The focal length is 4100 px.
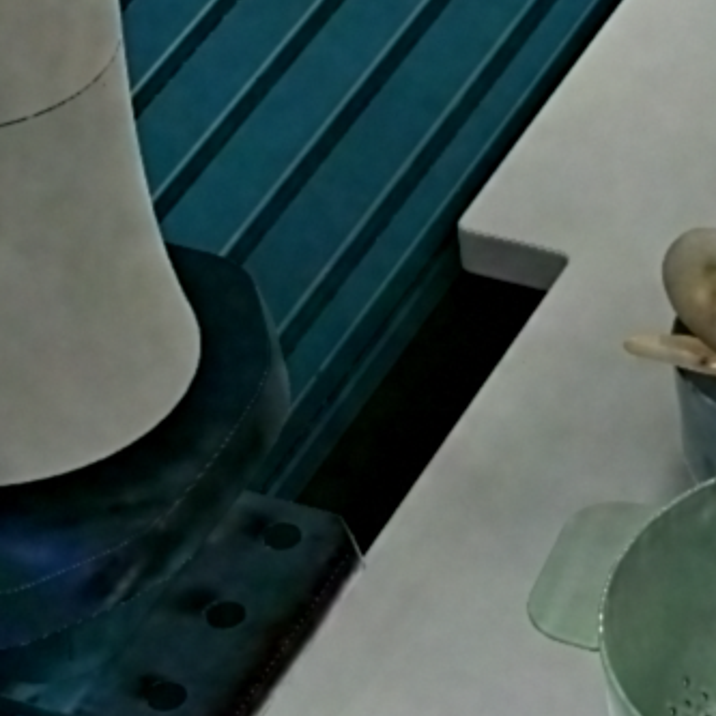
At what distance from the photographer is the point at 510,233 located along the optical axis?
5.637ft

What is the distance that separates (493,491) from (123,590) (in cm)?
20.0

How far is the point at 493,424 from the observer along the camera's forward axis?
63.83 inches

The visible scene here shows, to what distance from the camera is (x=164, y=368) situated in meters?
1.463

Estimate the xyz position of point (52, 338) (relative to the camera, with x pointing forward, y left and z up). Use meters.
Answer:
(1.422, 0.106, 0.007)

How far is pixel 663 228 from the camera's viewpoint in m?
1.715

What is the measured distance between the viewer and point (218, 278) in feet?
5.110

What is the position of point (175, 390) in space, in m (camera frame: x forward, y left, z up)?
(1.469, 0.065, -0.011)

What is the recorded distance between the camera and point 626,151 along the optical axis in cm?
175.9

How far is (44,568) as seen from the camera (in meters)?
1.434

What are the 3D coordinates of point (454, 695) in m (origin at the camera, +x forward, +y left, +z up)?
(1.502, -0.035, -0.123)

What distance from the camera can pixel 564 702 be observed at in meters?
1.496

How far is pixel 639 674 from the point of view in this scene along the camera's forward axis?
143.8cm
